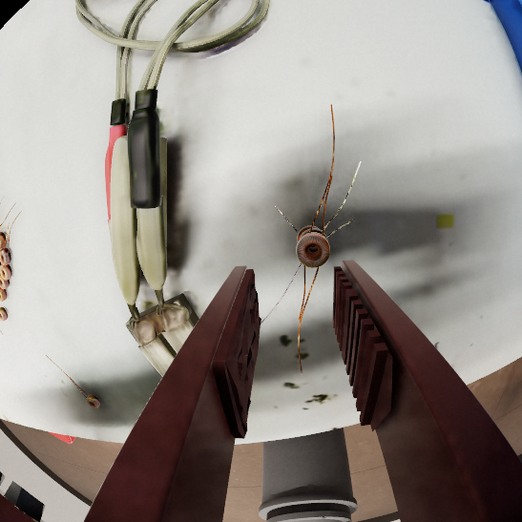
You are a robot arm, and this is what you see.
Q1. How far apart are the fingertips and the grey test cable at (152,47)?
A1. About 0.121 metres straight-line.

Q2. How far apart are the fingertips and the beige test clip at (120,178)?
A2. About 0.083 metres straight-line.

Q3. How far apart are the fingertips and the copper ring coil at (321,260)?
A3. About 0.024 metres straight-line.

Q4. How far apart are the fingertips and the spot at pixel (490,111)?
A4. About 0.152 metres straight-line.

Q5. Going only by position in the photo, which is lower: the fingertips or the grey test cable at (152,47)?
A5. The fingertips are lower in the photo.

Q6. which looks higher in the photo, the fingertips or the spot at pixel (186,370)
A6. In the photo, the fingertips appear higher than the spot at pixel (186,370).

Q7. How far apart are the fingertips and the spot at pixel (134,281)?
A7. About 0.078 metres straight-line.

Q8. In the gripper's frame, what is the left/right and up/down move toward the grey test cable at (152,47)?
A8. Shift 0.060 metres left and 0.101 metres up.

